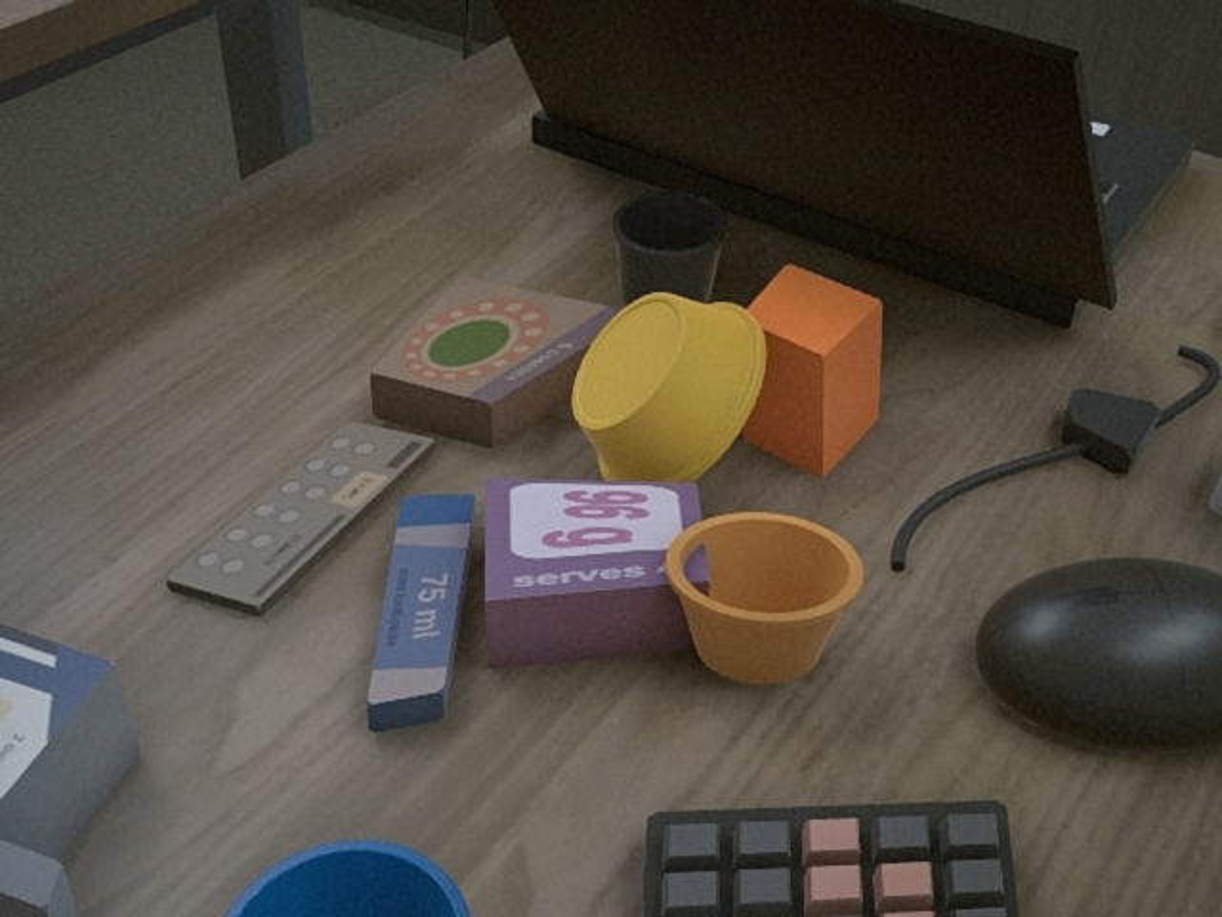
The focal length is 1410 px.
Input: How far does the patterned box at (x=512, y=360) lie from the point of view of this shot?
Output: About 62.6 cm.
Input: Teleop here, how wide is the orange toy cup at (x=778, y=556) so I can set the jaws?
Output: About 6.5 cm.
Input: Give me the direct distance from the flat grey pack at (x=298, y=522) to the computer mouse at (x=1083, y=671).
Output: About 30.4 cm.
